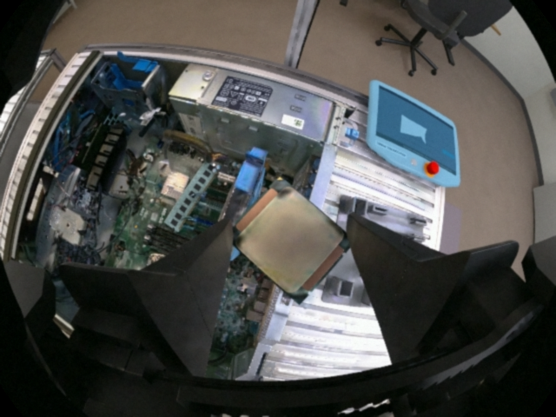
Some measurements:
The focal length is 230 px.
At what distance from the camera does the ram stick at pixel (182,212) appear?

Approximately 0.361 metres.

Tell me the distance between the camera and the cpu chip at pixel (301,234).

Approximately 0.113 metres.

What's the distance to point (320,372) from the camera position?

Approximately 0.368 metres.

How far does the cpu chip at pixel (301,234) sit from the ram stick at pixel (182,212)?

Approximately 0.303 metres.

